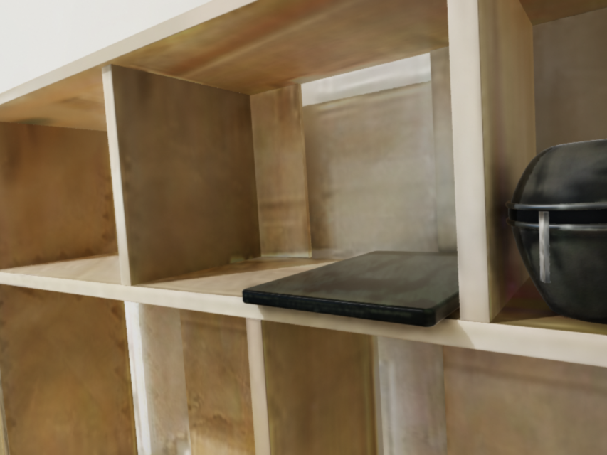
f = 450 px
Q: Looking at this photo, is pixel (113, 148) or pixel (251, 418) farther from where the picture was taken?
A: Pixel (251, 418)
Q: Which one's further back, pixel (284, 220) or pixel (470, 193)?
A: Pixel (284, 220)
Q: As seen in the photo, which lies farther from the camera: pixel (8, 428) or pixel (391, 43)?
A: Pixel (8, 428)
